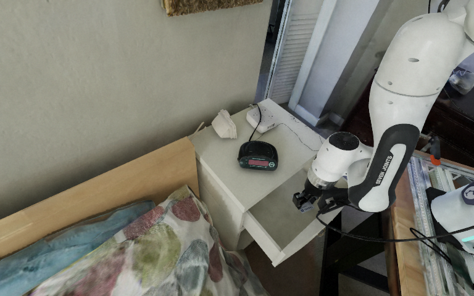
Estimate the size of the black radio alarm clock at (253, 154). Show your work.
Real size ≈ 13.8 cm
Endpoints: (238, 153), (278, 157)
Size in pixels = sqrt((278 - 238)^2 + (157 - 153)^2) = 40 px
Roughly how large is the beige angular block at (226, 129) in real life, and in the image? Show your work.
Real size ≈ 10.6 cm
Endpoints: (217, 114), (231, 138)
Size in pixels = sqrt((231 - 217)^2 + (138 - 114)^2) = 28 px
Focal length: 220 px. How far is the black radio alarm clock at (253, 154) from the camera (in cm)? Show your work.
Depth = focal length * real size / size in pixels = 220 * 13.8 / 40 = 75.9 cm
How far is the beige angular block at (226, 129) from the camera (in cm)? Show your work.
Depth = focal length * real size / size in pixels = 220 * 10.6 / 28 = 83.3 cm
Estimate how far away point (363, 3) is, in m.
1.255
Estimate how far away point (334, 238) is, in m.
1.174
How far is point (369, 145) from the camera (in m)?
1.344
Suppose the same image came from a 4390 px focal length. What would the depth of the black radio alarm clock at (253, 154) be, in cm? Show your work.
Depth = focal length * real size / size in pixels = 4390 * 13.8 / 40 = 1514.5 cm
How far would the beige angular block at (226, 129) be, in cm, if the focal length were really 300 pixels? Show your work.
Depth = focal length * real size / size in pixels = 300 * 10.6 / 28 = 113.6 cm
